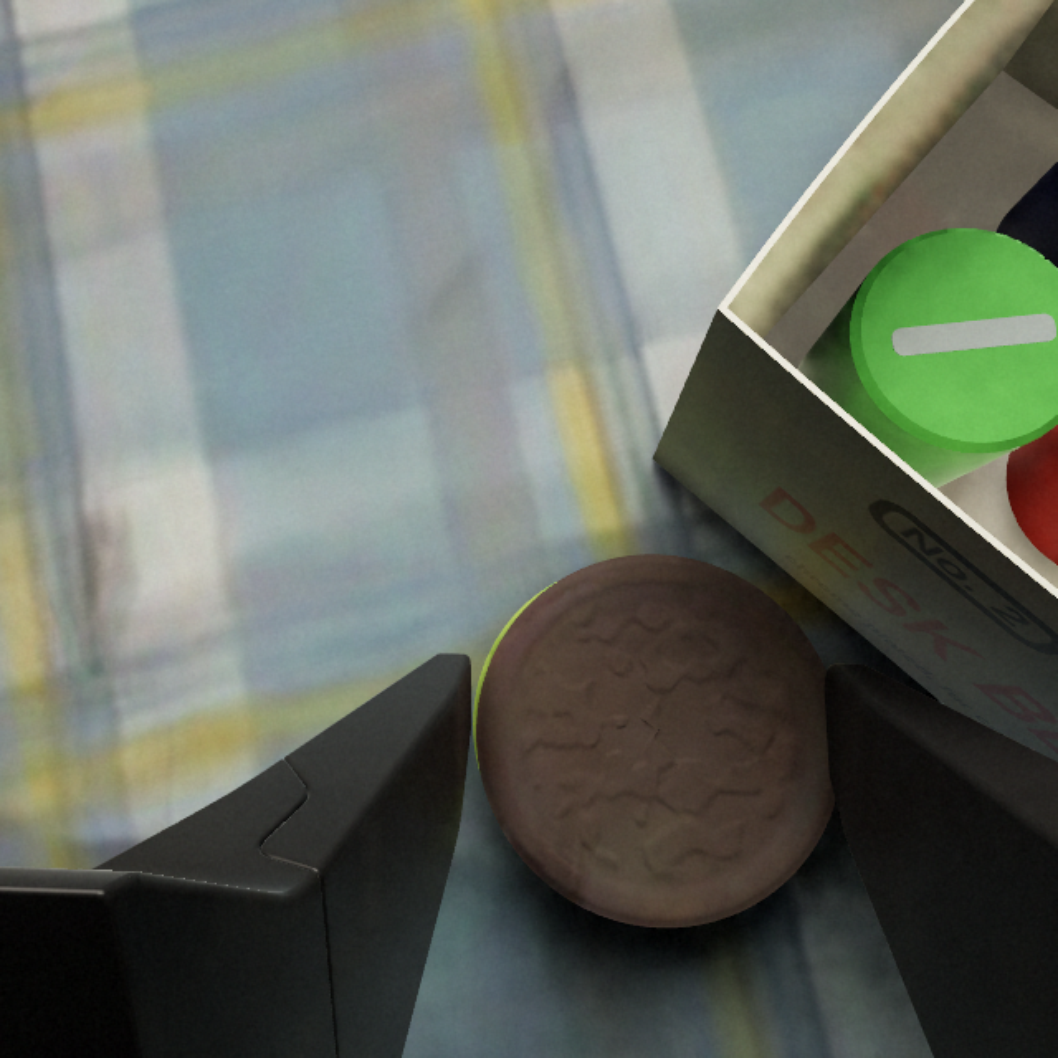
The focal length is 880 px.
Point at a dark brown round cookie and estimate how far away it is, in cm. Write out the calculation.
Position in the image: (660, 820)
Endpoints: (639, 555), (667, 927)
Size in pixels = √((667 - 639)² + (927 - 555)²) = 373 px
Physical size ≈ 4.4 cm
Depth = focal length × physical size / size in pixels = 880 × 4.4 / 373 = 10.4 cm
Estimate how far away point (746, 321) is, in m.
0.11
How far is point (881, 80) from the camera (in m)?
0.14
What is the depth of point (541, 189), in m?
0.14
